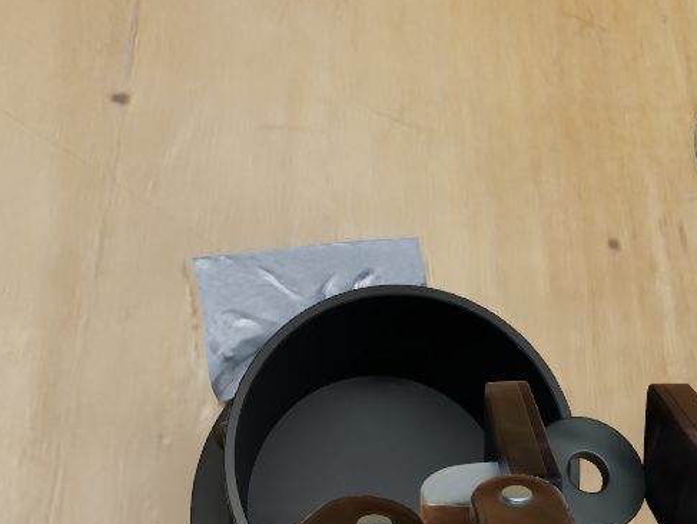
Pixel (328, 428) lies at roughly 27.8 centimetres from the camera.
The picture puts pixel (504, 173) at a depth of 32.4 centimetres.
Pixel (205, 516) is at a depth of 26.5 centimetres.
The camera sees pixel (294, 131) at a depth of 32.4 centimetres.
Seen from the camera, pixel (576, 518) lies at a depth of 15.9 centimetres.
